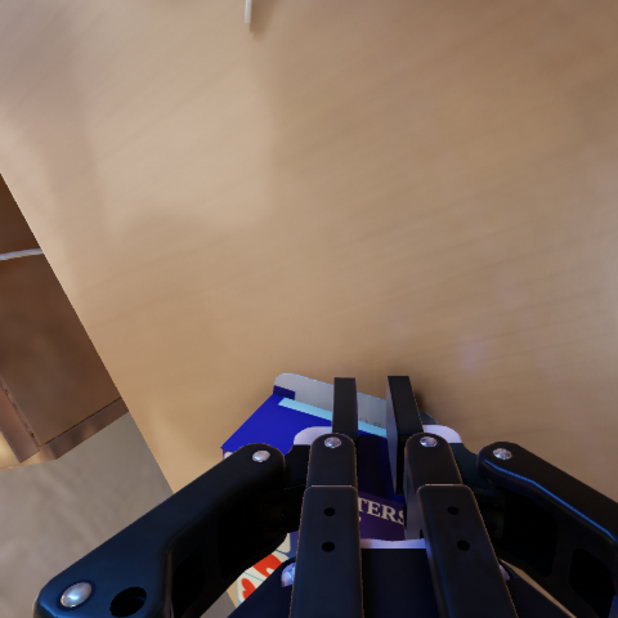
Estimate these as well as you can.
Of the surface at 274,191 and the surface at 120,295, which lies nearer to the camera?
That's the surface at 274,191.

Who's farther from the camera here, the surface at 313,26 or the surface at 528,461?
The surface at 313,26 lies farther out.

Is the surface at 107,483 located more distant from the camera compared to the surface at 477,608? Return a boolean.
true

